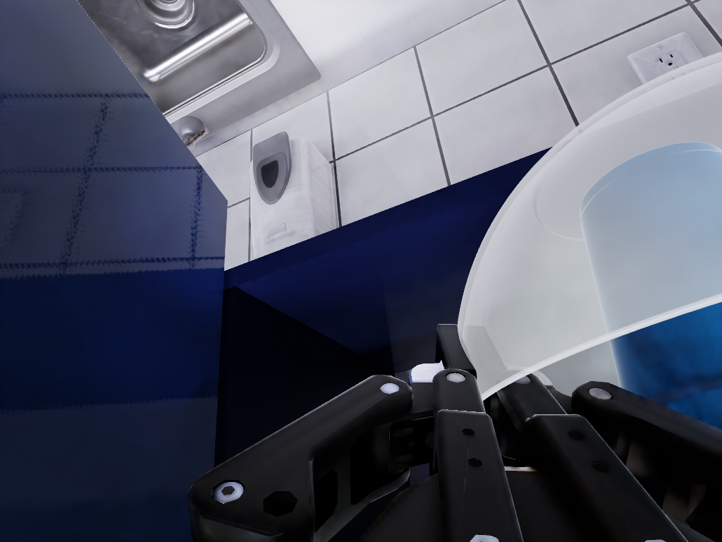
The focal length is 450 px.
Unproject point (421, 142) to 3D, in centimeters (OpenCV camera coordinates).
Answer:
(10.6, -22.4, 79.5)

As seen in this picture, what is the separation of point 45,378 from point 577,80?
0.77 meters

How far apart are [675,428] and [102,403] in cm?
21.1

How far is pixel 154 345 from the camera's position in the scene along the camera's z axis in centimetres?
24.6

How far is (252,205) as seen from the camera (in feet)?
2.61

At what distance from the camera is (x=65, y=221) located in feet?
0.65

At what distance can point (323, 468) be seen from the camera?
0.313ft

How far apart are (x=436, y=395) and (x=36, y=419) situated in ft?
0.49

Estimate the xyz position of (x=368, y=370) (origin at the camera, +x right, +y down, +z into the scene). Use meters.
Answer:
(0.009, 0.120, 0.551)

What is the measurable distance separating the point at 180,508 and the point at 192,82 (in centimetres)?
95.1

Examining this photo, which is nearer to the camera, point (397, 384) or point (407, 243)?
point (397, 384)

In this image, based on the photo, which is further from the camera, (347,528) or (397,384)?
(347,528)

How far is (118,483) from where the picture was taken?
0.20 meters

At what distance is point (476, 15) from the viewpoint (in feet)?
2.82

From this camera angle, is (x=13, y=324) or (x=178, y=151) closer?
(x=13, y=324)

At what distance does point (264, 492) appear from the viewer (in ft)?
0.27

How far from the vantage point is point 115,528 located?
195 mm

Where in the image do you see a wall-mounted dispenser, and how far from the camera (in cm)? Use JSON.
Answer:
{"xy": [279, 157], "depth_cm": 78.3}
